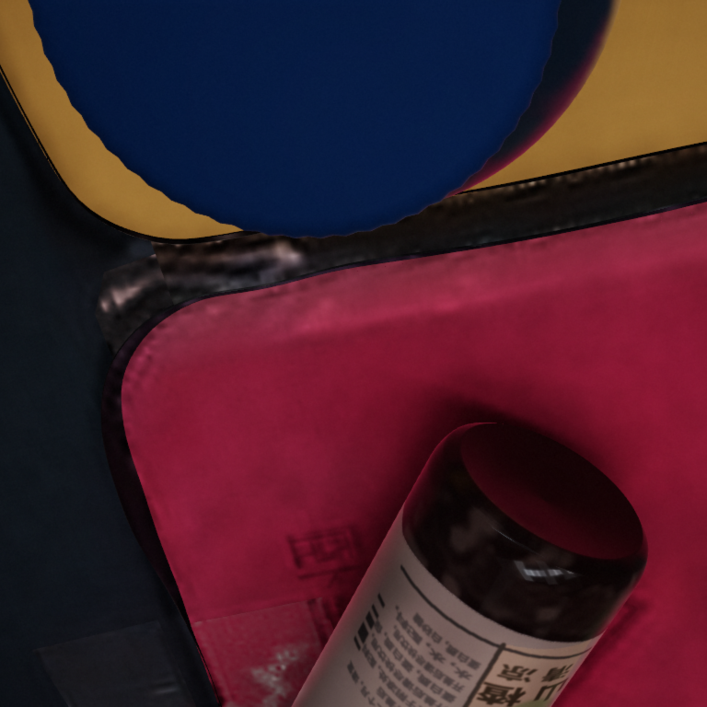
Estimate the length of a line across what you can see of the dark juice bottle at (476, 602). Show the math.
Real span ~ 6.5 cm
Endpoints: (378, 548), (583, 661)
Span in the image = sqrt((583 - 378)**2 + (661 - 548)**2) = 234 px
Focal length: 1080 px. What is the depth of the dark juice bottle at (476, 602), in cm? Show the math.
Distance from the camera = focal length * real span / span in the image = 1080 * 6.5 / 234 = 30.0 cm
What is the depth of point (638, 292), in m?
0.313
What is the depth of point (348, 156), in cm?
8.3
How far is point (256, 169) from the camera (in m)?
0.083
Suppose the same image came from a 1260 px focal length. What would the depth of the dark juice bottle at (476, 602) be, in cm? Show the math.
Distance from the camera = focal length * real span / span in the image = 1260 * 6.5 / 234 = 35.0 cm
